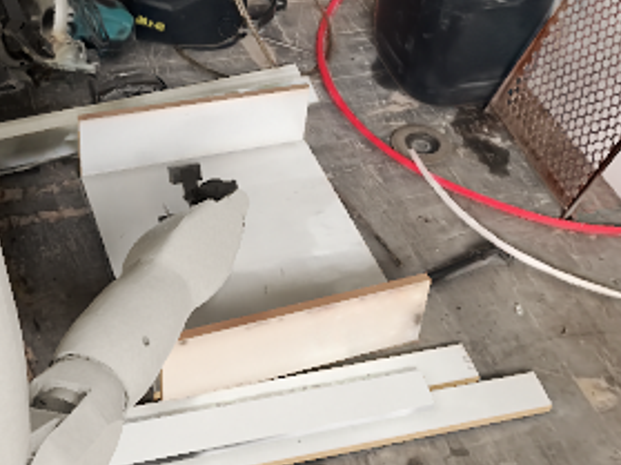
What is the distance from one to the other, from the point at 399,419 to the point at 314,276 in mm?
286

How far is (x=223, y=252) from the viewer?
123.1 cm

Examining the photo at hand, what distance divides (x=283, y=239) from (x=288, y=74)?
45.5 centimetres

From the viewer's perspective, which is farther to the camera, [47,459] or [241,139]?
[241,139]

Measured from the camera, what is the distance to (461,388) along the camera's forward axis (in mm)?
1504

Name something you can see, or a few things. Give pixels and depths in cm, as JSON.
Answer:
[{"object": "circular saw", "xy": [58, 30], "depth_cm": 181.9}, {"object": "black jerrycan", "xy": [459, 23], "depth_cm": 184.8}]

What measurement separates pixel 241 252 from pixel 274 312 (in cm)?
25.6

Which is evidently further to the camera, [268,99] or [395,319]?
[268,99]

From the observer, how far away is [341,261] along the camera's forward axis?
1659 mm

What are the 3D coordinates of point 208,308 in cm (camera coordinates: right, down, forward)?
(-15.3, 11.2, 155.7)

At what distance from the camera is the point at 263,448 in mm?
1394

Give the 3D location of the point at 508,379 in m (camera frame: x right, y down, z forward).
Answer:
(0.298, 0.218, 1.526)

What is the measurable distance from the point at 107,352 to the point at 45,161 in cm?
77.9

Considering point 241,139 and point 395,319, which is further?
point 241,139

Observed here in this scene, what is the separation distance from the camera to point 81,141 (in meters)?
1.67

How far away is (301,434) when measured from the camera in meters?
1.41

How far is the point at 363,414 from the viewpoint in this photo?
143.2 centimetres

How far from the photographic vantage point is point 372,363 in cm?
151.9
